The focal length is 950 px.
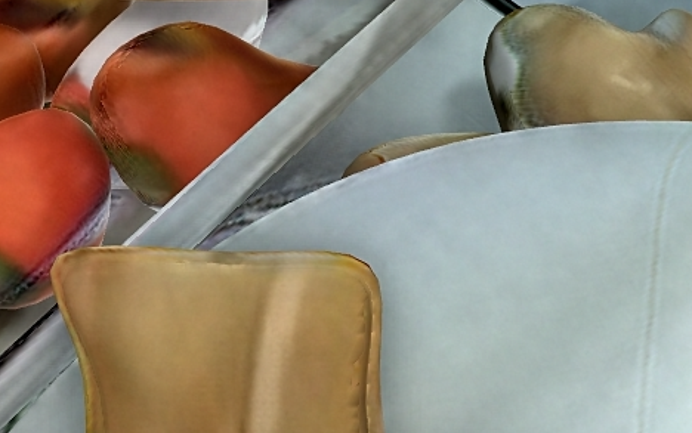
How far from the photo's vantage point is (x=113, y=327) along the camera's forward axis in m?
0.187

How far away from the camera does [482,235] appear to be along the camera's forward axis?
0.222 meters

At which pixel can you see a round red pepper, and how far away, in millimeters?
(19, 223), 267 millimeters

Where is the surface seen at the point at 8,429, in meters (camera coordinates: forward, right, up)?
(0.290, -0.106, -0.067)

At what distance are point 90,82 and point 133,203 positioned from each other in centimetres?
4.9

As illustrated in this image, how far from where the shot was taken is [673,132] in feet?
0.800

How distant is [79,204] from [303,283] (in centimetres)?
10.9

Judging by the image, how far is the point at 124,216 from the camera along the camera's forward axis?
0.329 metres

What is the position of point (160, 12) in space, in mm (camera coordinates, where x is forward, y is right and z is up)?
(315, -63, 69)

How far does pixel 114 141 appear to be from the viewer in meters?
0.274

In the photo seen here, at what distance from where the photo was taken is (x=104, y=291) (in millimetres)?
189

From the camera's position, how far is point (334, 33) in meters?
0.357

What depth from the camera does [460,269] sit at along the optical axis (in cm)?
21.7

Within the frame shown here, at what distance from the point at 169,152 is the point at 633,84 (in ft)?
0.510
